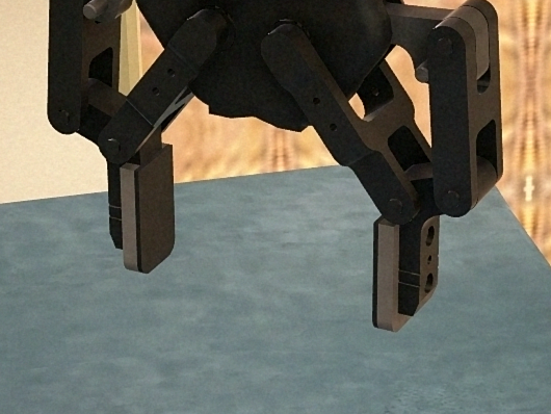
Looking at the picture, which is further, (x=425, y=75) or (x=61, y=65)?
(x=61, y=65)

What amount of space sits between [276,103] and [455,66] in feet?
0.20

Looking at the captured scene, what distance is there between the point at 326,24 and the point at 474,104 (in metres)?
0.05

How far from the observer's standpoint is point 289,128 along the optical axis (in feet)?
2.59

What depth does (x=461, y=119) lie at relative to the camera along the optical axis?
0.76 m

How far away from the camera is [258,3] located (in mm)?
776

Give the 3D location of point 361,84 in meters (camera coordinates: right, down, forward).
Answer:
(0.026, -0.036, 0.790)

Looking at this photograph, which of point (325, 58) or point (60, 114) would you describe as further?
point (60, 114)

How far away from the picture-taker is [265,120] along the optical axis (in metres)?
0.79

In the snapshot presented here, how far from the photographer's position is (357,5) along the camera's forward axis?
2.498ft

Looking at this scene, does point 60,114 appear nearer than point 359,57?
No

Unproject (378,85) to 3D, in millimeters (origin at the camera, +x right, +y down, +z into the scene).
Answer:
(31, -36, 796)

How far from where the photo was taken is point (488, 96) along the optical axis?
2.525 feet

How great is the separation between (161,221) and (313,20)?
0.343 feet

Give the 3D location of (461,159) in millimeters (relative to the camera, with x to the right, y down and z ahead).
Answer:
(53, -14, 765)

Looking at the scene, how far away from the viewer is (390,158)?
2.554 feet

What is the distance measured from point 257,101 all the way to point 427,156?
0.05 meters

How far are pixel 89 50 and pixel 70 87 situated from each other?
0.01 m

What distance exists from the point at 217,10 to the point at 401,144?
0.07 metres

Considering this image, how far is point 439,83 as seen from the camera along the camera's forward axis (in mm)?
758

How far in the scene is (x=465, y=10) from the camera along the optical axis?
2.492ft
